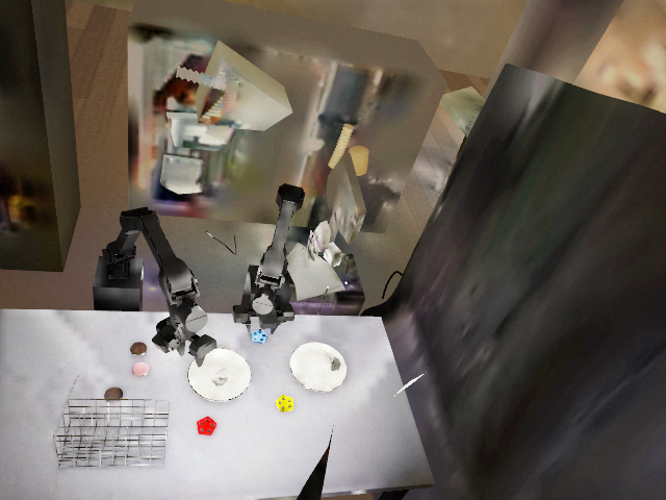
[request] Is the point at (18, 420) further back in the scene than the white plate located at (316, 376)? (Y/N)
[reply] N
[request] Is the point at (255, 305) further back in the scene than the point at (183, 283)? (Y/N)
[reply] Y
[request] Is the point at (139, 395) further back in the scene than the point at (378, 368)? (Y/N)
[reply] N
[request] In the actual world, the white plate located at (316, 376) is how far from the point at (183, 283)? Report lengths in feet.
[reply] 1.8
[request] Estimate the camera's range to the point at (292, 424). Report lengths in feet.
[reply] 4.8
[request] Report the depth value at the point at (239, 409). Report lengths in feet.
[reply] 4.8
